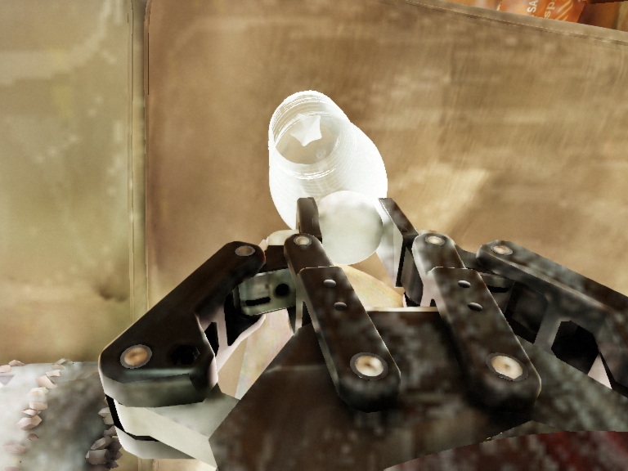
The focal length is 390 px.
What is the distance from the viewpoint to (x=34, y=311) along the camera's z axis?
1.249 ft

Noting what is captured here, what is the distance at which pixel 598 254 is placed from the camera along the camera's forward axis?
42.6cm

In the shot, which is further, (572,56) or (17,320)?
(17,320)

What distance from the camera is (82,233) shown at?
0.355 m

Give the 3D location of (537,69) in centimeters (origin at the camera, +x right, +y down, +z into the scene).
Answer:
(18.2, -13.7, 34.4)

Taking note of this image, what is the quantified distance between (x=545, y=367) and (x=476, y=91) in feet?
1.013

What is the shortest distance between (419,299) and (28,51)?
0.344m

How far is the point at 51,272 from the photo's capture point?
1.198 ft

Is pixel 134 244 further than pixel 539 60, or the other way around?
pixel 134 244

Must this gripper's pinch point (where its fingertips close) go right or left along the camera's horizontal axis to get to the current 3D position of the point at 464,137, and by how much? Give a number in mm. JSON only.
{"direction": "right", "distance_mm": 119}

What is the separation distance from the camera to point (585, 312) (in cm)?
10.5

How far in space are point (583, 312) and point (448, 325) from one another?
0.130ft

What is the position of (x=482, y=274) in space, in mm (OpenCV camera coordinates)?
(50, 12, 125)

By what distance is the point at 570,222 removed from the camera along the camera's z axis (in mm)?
410

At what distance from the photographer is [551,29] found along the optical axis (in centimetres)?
34.4

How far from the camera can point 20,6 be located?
0.895ft

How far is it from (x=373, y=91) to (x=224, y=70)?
0.122 meters

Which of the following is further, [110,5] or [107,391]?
[110,5]

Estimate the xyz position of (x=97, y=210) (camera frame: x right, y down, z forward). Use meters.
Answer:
(-0.205, -0.024, 0.349)

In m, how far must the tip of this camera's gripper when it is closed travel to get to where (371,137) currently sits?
0.190

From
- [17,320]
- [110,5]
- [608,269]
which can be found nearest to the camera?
[110,5]

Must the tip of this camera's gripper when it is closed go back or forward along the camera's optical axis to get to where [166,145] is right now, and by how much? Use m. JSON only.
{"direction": "forward", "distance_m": 0.157}

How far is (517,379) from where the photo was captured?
7.5 cm

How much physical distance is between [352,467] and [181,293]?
57mm

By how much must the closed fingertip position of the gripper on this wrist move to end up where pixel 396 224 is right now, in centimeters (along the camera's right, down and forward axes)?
(1.7, 0.3, -2.8)

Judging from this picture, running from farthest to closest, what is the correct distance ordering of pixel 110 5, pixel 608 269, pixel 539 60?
pixel 608 269 > pixel 539 60 > pixel 110 5

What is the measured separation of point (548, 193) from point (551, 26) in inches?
5.65
